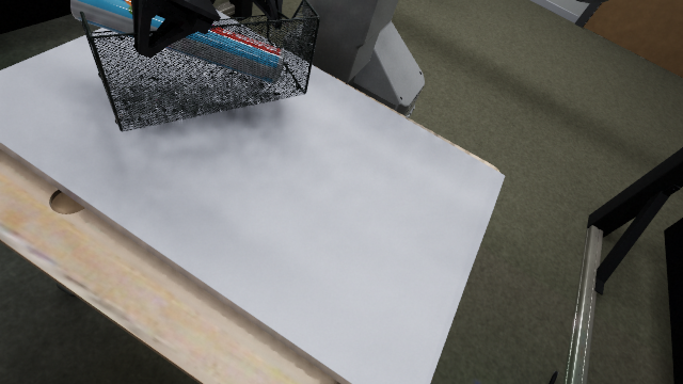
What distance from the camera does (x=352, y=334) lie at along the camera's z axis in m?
0.505

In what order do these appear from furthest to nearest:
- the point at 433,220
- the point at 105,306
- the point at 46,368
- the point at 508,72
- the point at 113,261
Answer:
the point at 508,72 → the point at 46,368 → the point at 433,220 → the point at 113,261 → the point at 105,306

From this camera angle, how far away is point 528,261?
4.764ft

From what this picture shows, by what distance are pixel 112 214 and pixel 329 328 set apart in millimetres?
327

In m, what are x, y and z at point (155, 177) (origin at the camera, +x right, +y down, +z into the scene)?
(-0.274, -0.021, 0.570)

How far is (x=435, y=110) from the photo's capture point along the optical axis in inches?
73.56

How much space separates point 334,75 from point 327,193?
53.9 centimetres

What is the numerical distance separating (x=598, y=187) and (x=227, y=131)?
182.8cm

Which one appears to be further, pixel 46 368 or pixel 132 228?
pixel 46 368

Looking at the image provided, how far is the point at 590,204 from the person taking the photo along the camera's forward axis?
173.9cm

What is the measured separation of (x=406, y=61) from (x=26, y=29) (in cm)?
148.7

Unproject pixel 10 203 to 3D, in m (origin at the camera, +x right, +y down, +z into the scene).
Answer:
(-0.447, 0.015, 0.523)

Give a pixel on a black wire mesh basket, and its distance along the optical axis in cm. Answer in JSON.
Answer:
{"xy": [308, 45], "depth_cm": 58.8}

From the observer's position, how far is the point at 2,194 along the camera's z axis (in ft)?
1.729

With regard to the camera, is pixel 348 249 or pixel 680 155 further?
pixel 680 155

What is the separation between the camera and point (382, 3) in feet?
3.031

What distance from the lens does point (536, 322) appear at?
4.276 ft

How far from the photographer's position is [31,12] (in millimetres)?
1371
